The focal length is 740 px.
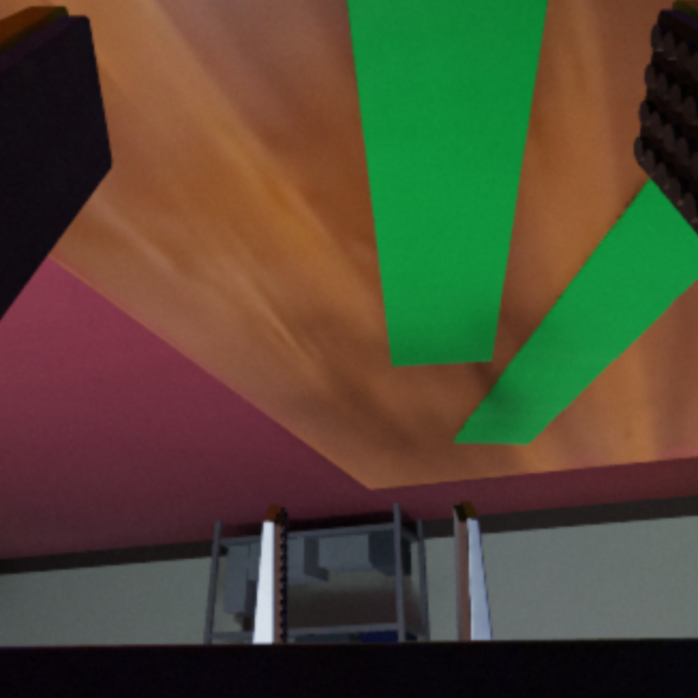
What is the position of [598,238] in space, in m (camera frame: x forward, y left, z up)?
(0.277, -0.095, 0.044)

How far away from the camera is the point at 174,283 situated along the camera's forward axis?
30.9 cm

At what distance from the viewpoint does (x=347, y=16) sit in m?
0.175

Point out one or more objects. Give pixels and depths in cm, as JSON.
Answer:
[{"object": "green band", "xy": [446, 82], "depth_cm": 19.3}]

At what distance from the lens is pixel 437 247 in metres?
0.276

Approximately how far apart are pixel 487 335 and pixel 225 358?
0.129 metres

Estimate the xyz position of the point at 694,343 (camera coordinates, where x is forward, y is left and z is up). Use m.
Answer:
(0.368, -0.169, 0.007)

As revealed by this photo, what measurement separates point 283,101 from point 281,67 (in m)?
0.014

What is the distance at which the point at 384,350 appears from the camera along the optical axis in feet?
1.224

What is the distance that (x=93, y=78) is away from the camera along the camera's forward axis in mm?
85

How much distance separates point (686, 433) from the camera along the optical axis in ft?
1.638

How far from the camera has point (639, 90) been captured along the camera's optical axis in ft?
0.658

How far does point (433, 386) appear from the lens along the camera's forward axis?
419 millimetres
